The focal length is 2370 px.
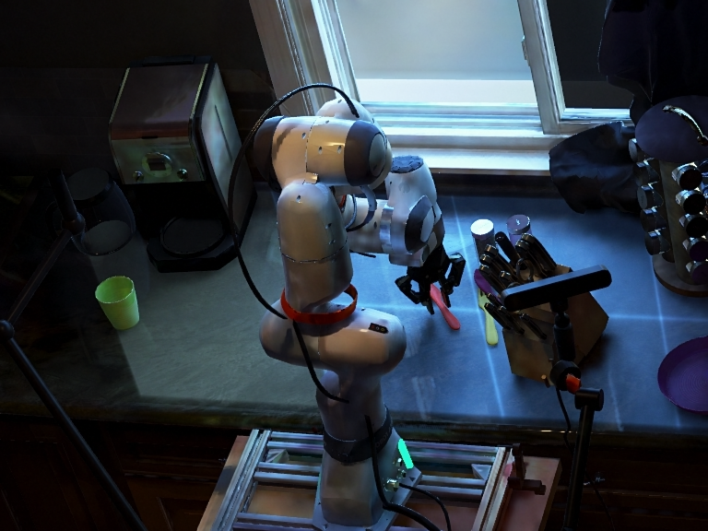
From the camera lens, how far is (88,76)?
475.0 cm

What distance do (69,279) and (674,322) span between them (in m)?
1.23

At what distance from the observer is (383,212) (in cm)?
415.3

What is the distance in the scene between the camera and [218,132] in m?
4.56

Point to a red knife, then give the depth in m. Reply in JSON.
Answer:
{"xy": [439, 302], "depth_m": 4.447}

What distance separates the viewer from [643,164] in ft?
13.87

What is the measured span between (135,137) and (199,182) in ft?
0.87

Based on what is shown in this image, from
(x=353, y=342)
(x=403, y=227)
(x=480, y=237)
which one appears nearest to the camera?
(x=353, y=342)

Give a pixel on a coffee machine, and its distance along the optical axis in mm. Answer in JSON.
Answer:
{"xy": [184, 219], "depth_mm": 4724}

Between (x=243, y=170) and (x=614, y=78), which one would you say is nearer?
(x=614, y=78)

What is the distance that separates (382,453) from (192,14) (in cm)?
101.6

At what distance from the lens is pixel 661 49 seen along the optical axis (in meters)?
4.18

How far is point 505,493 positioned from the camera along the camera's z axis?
408.3 cm

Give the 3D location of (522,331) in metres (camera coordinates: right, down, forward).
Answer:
(0.296, 0.116, 4.173)

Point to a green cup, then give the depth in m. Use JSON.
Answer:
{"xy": [114, 289], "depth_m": 4.587}

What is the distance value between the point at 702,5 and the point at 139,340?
4.101ft

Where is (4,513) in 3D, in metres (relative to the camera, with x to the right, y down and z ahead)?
(-0.705, 0.498, 4.775)

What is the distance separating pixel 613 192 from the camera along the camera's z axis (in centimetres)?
445.2

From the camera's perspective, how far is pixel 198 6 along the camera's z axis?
4.55m
